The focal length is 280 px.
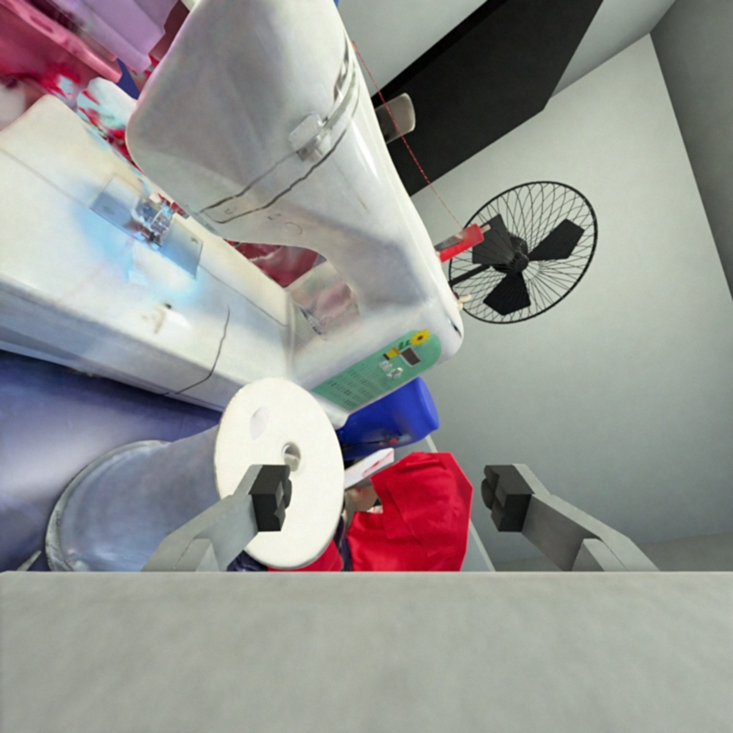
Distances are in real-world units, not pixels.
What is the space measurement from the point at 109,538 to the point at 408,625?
9.47 inches

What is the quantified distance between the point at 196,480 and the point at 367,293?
0.232 metres

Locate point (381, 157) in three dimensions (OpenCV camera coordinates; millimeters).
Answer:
(10, -149, 196)

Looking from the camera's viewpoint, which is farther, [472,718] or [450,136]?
[450,136]

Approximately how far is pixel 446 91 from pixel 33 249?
1502mm

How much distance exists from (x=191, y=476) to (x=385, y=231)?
8.62 inches

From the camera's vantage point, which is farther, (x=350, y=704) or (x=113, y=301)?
(x=113, y=301)

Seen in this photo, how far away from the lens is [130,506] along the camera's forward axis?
184 millimetres

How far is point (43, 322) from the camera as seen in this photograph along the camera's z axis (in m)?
0.183

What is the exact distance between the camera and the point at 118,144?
0.291 meters

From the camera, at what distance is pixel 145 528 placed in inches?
7.06

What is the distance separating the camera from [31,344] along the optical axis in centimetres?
19.7

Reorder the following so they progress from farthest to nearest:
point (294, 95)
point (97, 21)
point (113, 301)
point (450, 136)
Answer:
point (450, 136)
point (97, 21)
point (113, 301)
point (294, 95)

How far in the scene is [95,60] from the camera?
261 millimetres

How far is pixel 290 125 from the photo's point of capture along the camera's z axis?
0.502ft

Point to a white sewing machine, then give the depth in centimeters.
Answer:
(130, 259), 21.9 centimeters

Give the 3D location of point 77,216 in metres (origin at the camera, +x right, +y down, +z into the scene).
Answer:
(-0.206, -0.107, 0.196)

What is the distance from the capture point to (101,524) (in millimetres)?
191
